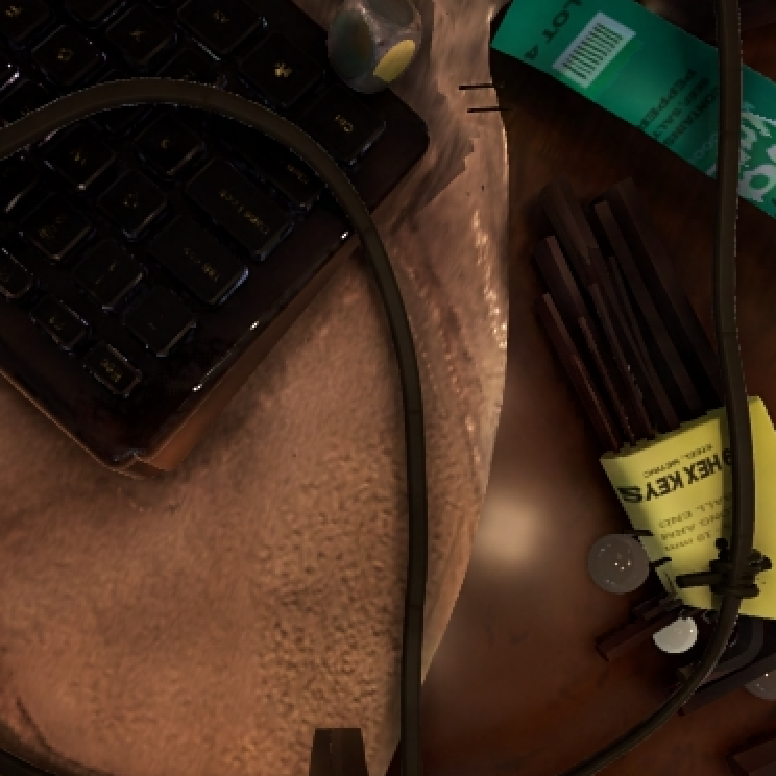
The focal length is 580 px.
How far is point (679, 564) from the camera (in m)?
0.169
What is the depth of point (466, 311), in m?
0.174
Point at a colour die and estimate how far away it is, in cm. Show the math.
Pixel: (380, 23)
Edge pixels: (342, 6), (406, 70)
Apparent size = √((406 − 342)² + (70 − 6)²) = 91 px
Physical size ≈ 2.5 cm
Depth = focal length × physical size / apparent size = 580 × 2.5 / 91 = 15.9 cm
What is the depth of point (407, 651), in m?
0.167
